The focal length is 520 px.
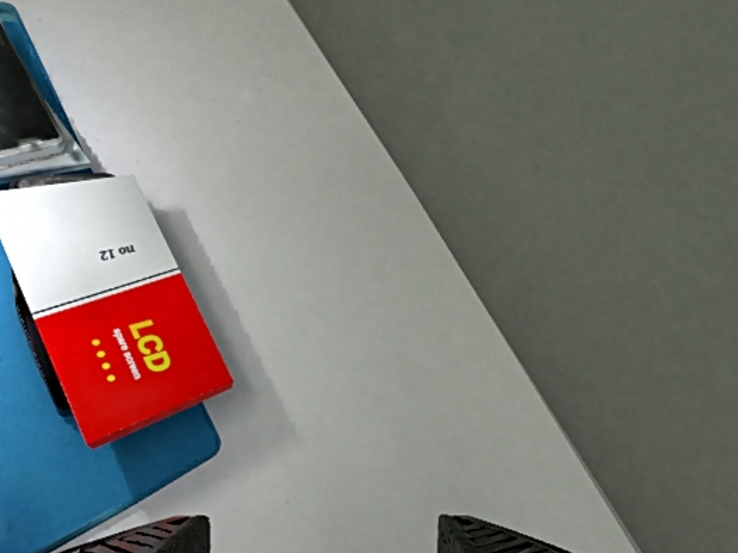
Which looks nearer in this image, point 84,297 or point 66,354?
point 66,354

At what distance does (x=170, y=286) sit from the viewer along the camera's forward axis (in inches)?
13.06

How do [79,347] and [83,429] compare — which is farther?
[79,347]

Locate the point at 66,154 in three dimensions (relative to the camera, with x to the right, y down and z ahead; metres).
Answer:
(-0.221, -0.088, 0.381)

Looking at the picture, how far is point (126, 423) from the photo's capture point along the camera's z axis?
27.6cm

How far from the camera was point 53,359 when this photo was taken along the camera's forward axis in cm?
28.0

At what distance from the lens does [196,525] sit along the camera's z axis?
3.58 inches

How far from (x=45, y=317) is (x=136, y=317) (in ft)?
0.155

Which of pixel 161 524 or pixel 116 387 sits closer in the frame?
pixel 161 524

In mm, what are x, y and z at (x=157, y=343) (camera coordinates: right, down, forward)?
(-126, 40, 308)

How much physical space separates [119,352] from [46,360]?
0.044 metres

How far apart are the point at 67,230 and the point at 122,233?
0.031m

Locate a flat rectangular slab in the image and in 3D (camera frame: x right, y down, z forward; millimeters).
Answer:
[62,161], at (-222, -82, 376)

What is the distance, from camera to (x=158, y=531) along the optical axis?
0.085 m

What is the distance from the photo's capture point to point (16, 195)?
1.071ft

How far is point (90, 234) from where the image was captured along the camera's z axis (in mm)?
331

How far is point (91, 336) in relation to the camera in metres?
0.295

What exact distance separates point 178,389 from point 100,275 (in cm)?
8.9
